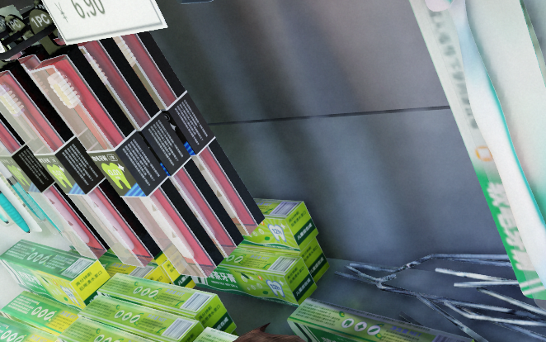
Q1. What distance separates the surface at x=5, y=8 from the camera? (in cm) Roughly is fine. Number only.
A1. 72

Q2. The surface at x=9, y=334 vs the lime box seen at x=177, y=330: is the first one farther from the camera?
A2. yes

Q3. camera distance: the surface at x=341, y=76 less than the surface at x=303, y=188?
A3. yes

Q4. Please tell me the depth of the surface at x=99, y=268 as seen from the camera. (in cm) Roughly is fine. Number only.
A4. 78

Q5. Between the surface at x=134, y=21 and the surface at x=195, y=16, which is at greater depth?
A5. surface at x=195, y=16

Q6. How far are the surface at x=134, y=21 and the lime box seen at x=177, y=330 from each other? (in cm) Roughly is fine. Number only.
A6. 41

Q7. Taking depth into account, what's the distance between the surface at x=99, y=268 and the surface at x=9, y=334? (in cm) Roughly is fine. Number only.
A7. 17

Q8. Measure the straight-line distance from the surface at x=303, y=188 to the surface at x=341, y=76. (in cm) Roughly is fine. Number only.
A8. 17

